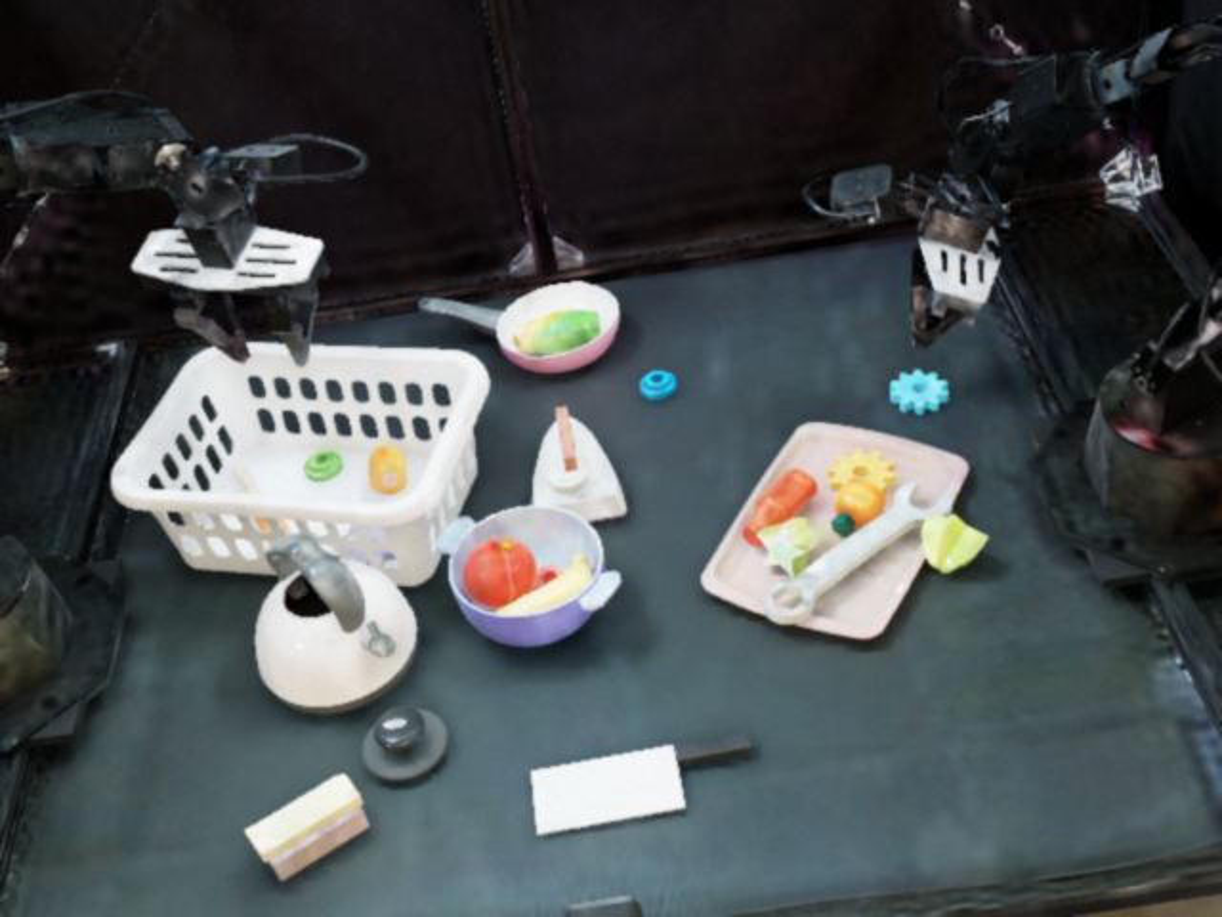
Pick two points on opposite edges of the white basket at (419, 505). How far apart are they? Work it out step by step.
Physical span ≈ 28.3 cm
Edges: (130, 443), (476, 471)
Span in the image = √((476 - 130)² + (471 - 443)²) = 347 px
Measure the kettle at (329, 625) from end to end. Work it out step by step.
Physical span ≈ 11.7 cm
Edges: (259, 617), (416, 637)
Span in the image = √((416 - 259)² + (637 - 617)²) = 158 px
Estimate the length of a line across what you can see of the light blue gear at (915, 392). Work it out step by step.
Physical span ≈ 5.0 cm
Edges: (889, 392), (948, 392)
Span in the image = 948 - 889 = 59 px
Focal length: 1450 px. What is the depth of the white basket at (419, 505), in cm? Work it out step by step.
Depth = focal length · physical span / span in the image = 1450 · 28.3 / 347 = 118.3 cm
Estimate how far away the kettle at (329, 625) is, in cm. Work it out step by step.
Depth = focal length · physical span / span in the image = 1450 · 11.7 / 158 = 107.4 cm
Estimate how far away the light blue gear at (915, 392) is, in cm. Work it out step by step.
Depth = focal length · physical span / span in the image = 1450 · 5.0 / 59 = 122.9 cm
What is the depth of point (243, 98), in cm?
132.7
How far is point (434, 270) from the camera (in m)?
1.47
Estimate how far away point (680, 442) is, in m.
1.26
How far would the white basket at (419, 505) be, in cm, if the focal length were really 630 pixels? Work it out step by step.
Depth = focal length · physical span / span in the image = 630 · 28.3 / 347 = 51.4 cm
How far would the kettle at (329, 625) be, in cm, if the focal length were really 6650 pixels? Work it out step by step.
Depth = focal length · physical span / span in the image = 6650 · 11.7 / 158 = 492.4 cm
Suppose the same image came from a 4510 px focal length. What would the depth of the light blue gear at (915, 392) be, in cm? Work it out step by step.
Depth = focal length · physical span / span in the image = 4510 · 5.0 / 59 = 382.2 cm
